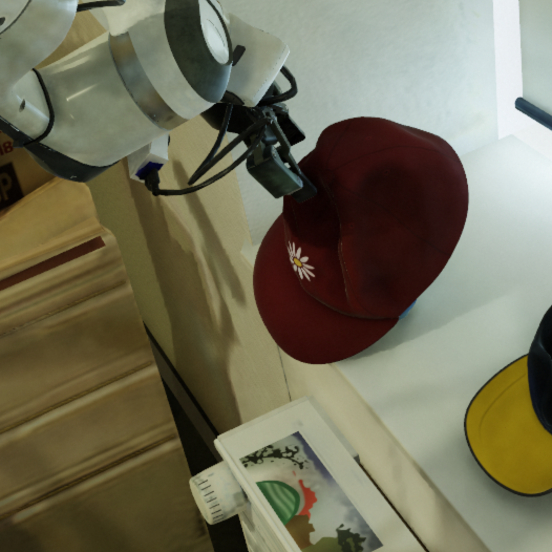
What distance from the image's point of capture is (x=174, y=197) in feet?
6.311

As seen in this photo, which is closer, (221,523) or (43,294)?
(43,294)

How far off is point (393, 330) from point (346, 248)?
0.490ft

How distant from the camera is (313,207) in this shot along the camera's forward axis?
1415 millimetres

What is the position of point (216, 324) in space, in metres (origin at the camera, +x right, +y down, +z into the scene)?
(-0.085, 0.070, 2.022)

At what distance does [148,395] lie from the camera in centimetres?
197.8

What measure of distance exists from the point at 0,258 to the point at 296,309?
0.577 m

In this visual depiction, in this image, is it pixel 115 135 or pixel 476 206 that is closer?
pixel 115 135

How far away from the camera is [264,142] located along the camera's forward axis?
130.5 cm

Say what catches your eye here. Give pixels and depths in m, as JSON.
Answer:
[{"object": "small white cylinder", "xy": [208, 485], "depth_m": 1.601}, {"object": "maroon cap", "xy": [391, 205], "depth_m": 1.362}]

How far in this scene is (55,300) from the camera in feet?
5.996

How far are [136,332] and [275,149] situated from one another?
0.668 m

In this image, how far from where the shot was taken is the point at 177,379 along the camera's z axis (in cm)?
251.4

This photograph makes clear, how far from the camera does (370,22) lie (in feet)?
5.069

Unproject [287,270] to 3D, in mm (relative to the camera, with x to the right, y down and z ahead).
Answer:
(12, -6, 1484)

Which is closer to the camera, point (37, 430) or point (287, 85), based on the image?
point (287, 85)

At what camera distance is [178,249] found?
2.049m

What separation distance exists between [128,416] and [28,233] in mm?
298
